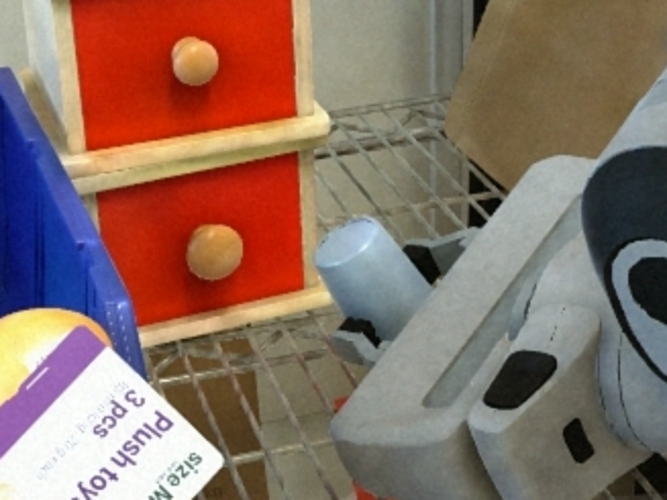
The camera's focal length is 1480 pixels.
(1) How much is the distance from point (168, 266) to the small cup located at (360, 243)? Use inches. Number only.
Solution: 5.4
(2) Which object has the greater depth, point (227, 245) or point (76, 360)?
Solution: point (227, 245)
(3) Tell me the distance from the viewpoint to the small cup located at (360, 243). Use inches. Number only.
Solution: 28.5
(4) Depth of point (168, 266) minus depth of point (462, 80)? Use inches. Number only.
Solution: -9.4
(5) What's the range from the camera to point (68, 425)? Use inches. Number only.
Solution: 21.8
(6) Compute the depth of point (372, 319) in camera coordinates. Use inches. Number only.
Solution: 28.8
